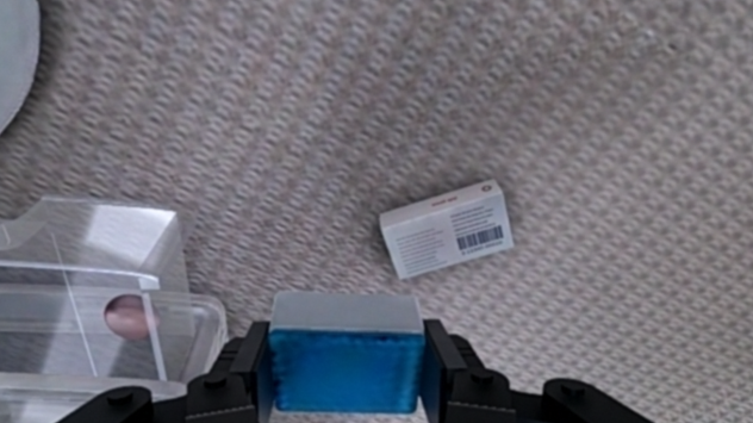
In the eye-in-hand camera, the up/down gap between the gripper's aim and the small white box @ (472, 210) is 0.033 m up.
Measured left/right from the fingertips, the small white box @ (472, 210) sits 0.057 m right.
The forward offset of the small white box @ (472, 210) from the gripper's fingertips along the tool axis is 0.077 m.
